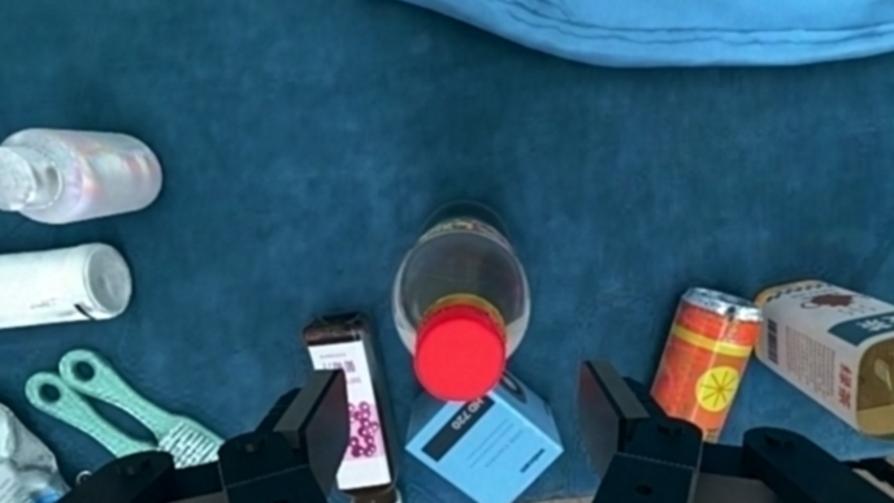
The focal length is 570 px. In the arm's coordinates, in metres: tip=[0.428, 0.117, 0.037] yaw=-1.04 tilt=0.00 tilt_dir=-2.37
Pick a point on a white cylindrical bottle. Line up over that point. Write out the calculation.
White cylindrical bottle: at (103, 283)
Spot straight below the gripper: (464, 354)
Error right in the picture ≈ -0.245 m
Error up in the picture ≈ -0.018 m (as if seen from straight overhead; perspective puts the point's pixel above the landing spot)
Picture right, in the arm's axes = (cos(yaw), sin(yaw)) = (cos(-1.04), sin(-1.04)) = (0.506, -0.862)
Picture up, in the arm's axes = (-sin(yaw), cos(yaw)) = (0.862, 0.506)
Move = error right × picture right + error up × picture up = -0.245 × (0.506, -0.862) + (-0.018) × (0.862, 0.506) = (-0.139, 0.202) m
New position = tip + move = (0.428, 0.117) + (-0.139, 0.202) = (0.289, 0.319) m
Distance to move = √((-0.139)² + 0.202²) = 0.245 m
Already lined up (within 0.02 m)? 0.245 ≥ 0.02, so no
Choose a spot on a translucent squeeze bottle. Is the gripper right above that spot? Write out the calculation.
Translucent squeeze bottle: at (103, 185)
Spot straight below the gripper: (464, 354)
Error right in the picture ≈ -0.206 m
Error up in the picture ≈ 0.049 m
Picture right, in the arm's axes = (cos(yaw), sin(yaw)) = (cos(-1.04), sin(-1.04)) = (0.506, -0.862)
Picture up, in the arm's axes = (-sin(yaw), cos(yaw)) = (0.862, 0.506)
Move = error right × picture right + error up × picture up = -0.206 × (0.506, -0.862) + 0.049 × (0.862, 0.506) = (-0.062, 0.202) m
New position = tip + move = (0.428, 0.117) + (-0.062, 0.202) = (0.366, 0.319) m
Distance to move = √((-0.062)² + 0.202²) = 0.211 m
Lined up (within 0.02 m)? 0.211 ≥ 0.02, so no
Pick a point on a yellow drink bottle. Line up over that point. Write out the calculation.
Yellow drink bottle: at (867, 364)
Spot straight below the gripper: (464, 354)
Error right in the picture ≈ 0.222 m
Error up in the picture ≈ -0.054 m
Picture right, in the arm's axes = (cos(yaw), sin(yaw)) = (cos(-1.04), sin(-1.04)) = (0.506, -0.862)
Picture up, in the arm's axes = (-sin(yaw), cos(yaw)) = (0.862, 0.506)
Move = error right × picture right + error up × picture up = 0.222 × (0.506, -0.862) + (-0.054) × (0.862, 0.506) = (0.066, -0.219) m
New position = tip + move = (0.428, 0.117) + (0.066, -0.219) = (0.494, -0.102) m
Distance to move = √(0.066² + (-0.219)²) = 0.229 m
Already lined up (within 0.02 m)? 0.229 ≥ 0.02, so no
